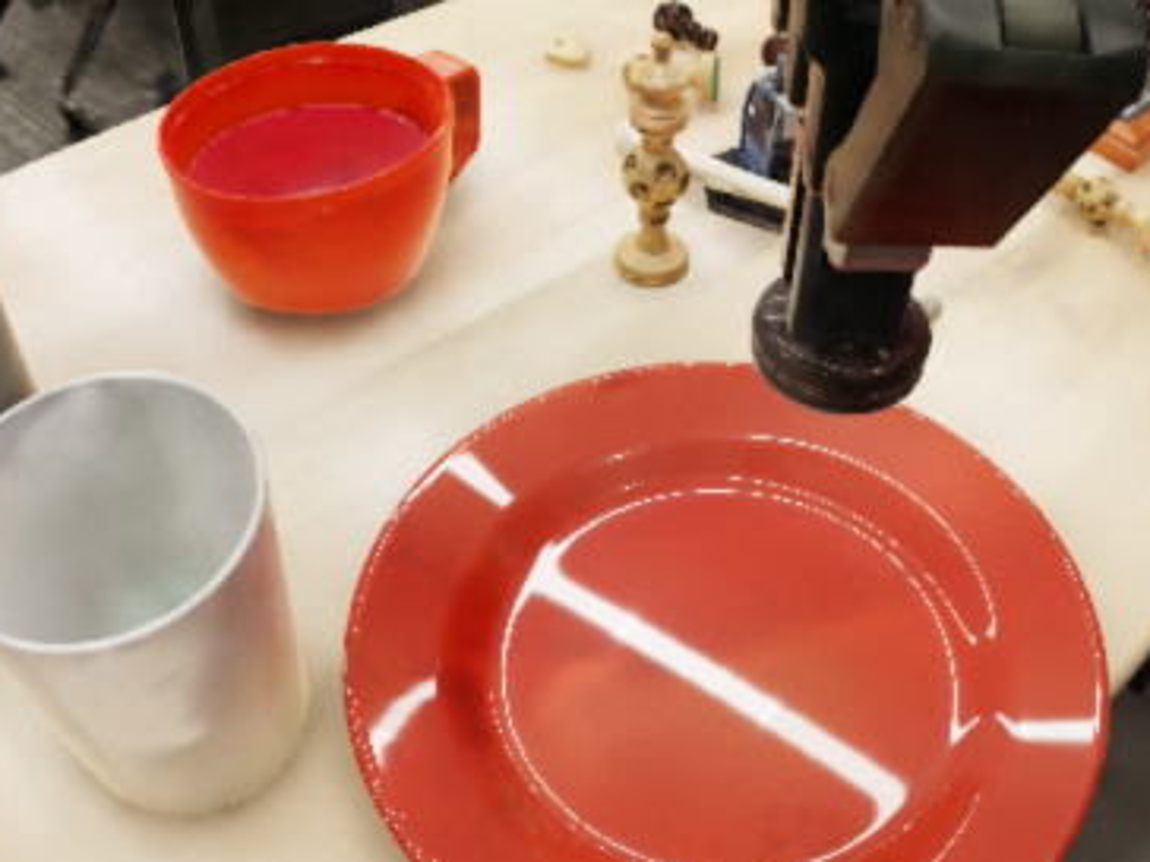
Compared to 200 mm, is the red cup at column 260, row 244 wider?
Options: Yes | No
No
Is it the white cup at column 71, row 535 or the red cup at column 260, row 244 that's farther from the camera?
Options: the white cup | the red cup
the red cup
